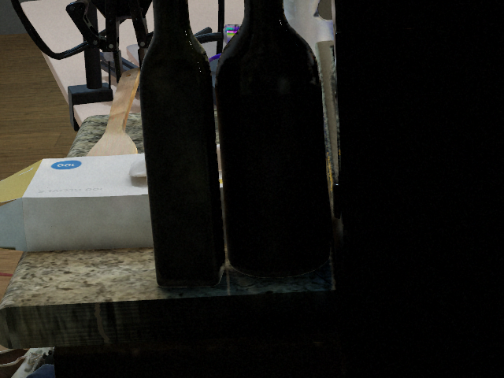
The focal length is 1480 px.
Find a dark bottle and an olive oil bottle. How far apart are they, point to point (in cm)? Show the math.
Dark bottle: at (201, 242), depth ≈ 121.7 cm
Olive oil bottle: at (271, 227), depth ≈ 122.3 cm
Offset in the image plane ≈ 5.9 cm
Depth offset = 122.3 - 121.7 = 0.6 cm
Distance = sqrt(offset in the image plane^2 + depth offset^2) = sqrt(5.9^2 + 0.6^2) = 5.9 cm
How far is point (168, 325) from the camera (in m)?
1.221
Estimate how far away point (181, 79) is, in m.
1.174
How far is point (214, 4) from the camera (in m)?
2.986
